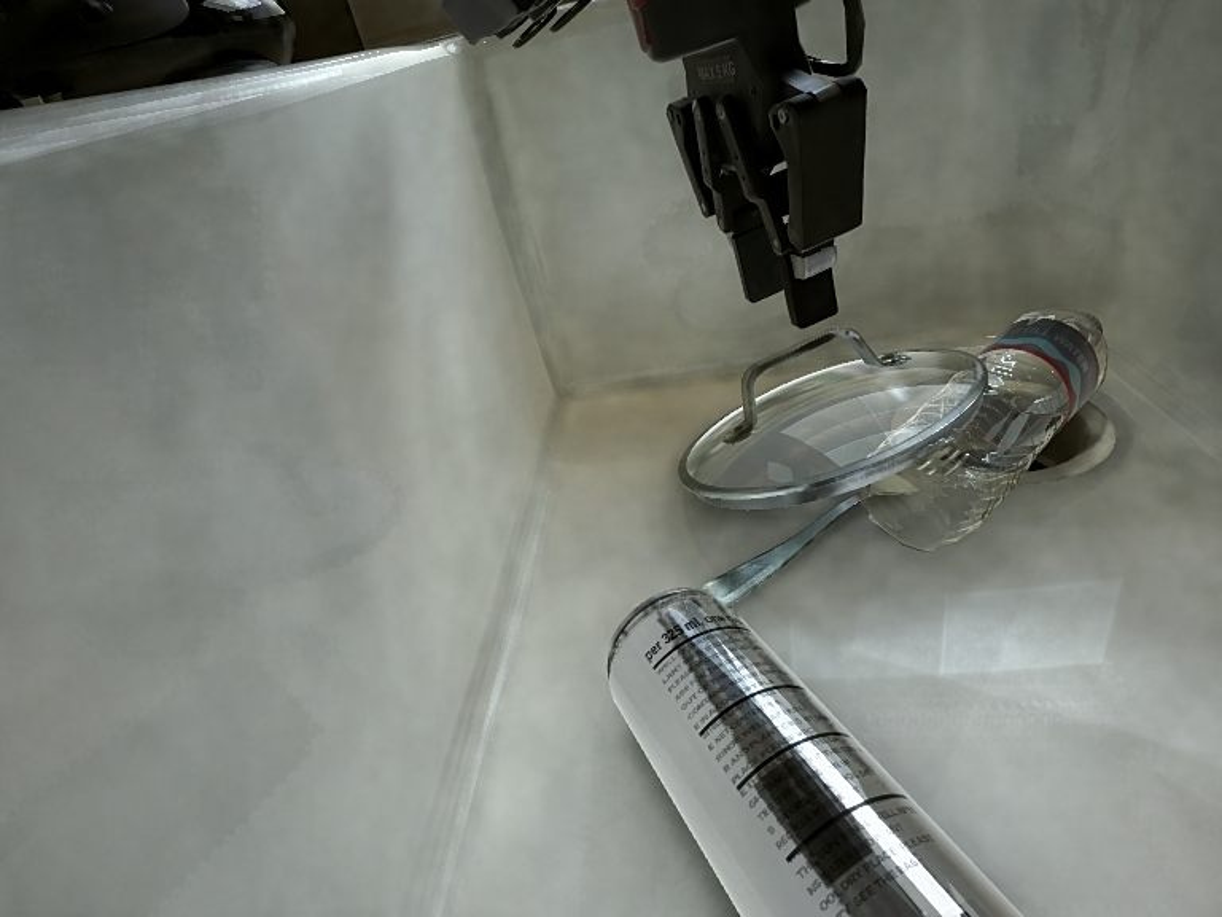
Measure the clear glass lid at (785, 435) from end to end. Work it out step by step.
True size ≈ 16.8 cm
Endpoints: (682, 484), (964, 351)
Apparent size = √((964 - 682)² + (484 - 351)²) = 312 px
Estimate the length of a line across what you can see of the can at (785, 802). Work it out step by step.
True size ≈ 5.4 cm
Endpoints: (714, 870), (854, 737)
Apparent size = √((854 - 714)² + (870 - 737)²) = 193 px
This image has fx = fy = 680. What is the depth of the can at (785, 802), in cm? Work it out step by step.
Depth = focal length · true size / apparent size = 680 · 5.4 / 193 = 19.0 cm
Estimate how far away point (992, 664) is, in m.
0.26
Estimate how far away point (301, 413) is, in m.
0.21
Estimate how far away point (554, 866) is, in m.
0.23
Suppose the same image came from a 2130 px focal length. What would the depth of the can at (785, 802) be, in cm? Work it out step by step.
Depth = focal length · true size / apparent size = 2130 · 5.4 / 193 = 59.6 cm
